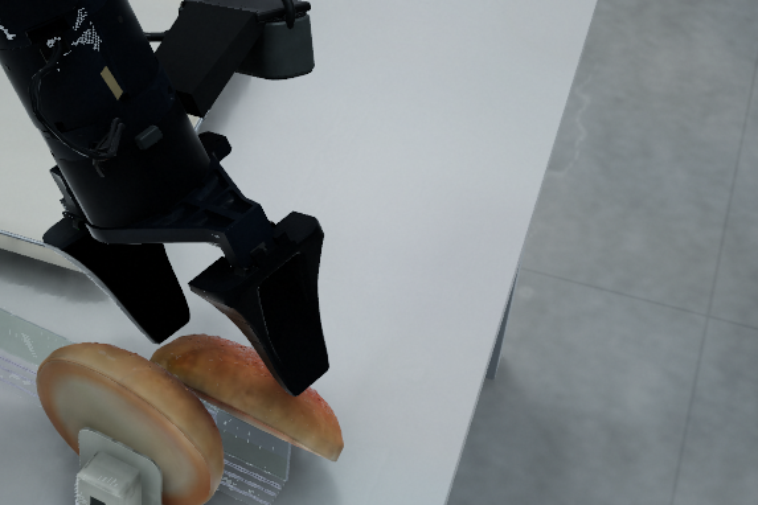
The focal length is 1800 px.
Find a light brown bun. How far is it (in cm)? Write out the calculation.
Pixel: (150, 395)
Edge pixels: (39, 366), (223, 469)
Size in pixels = sqrt((223 - 39)**2 + (469 - 366)**2) = 211 px
Real size ~ 9.2 cm
Distance = focal length * real size / size in pixels = 1800 * 9.2 / 211 = 78.5 cm
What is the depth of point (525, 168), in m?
0.99
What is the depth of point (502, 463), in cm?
179.4
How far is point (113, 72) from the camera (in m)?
0.71
